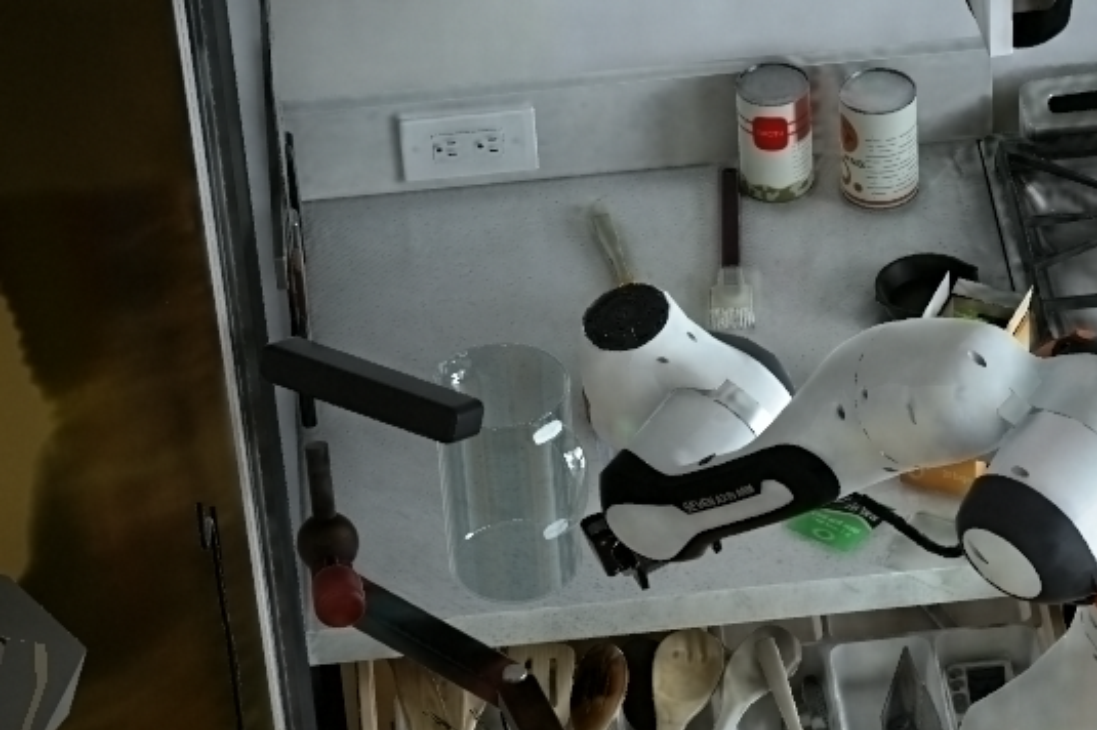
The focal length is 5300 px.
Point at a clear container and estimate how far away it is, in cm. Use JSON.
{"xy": [530, 505], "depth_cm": 447.2}
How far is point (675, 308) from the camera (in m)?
4.070
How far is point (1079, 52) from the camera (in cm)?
501.8
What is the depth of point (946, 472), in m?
4.617
